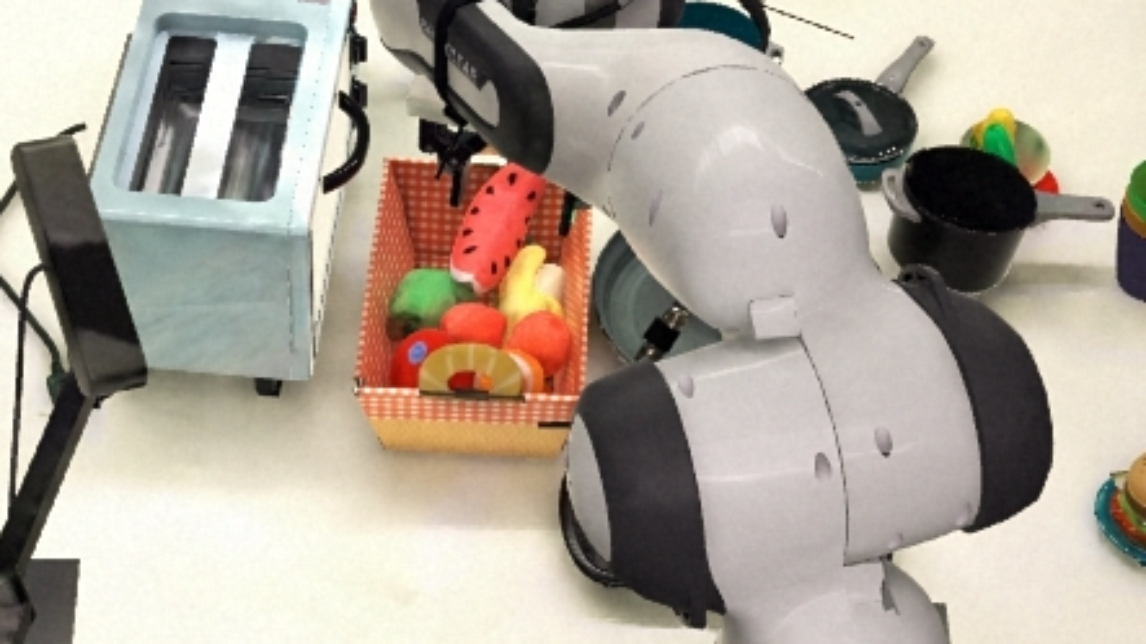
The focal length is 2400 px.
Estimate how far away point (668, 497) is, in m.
1.039
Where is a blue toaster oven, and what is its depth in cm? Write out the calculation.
Location: (249, 40)
Edges: (111, 91), (366, 156)
Apparent span = sqrt((366 - 111)^2 + (156 - 91)^2) = 263 px
Physical span ≈ 21.6 cm
Depth = focal length * physical span / apparent span = 2400 * 21.6 / 263 = 197.1 cm
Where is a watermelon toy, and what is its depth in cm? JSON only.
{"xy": [490, 218], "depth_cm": 201.3}
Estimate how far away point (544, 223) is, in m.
2.077
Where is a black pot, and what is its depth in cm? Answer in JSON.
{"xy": [973, 244], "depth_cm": 201.3}
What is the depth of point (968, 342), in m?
1.060
